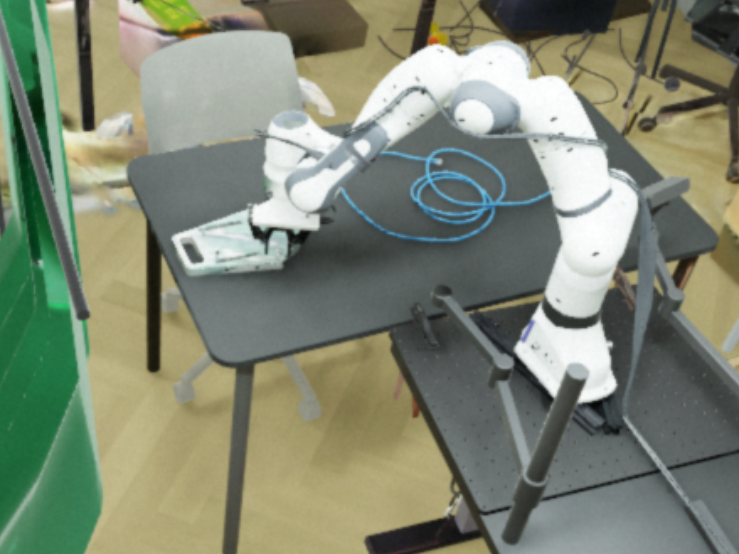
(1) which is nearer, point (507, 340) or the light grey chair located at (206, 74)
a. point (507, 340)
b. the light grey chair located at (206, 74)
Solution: a.
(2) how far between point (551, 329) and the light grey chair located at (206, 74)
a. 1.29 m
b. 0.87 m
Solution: a.
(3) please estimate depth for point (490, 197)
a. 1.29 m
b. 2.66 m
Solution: b.
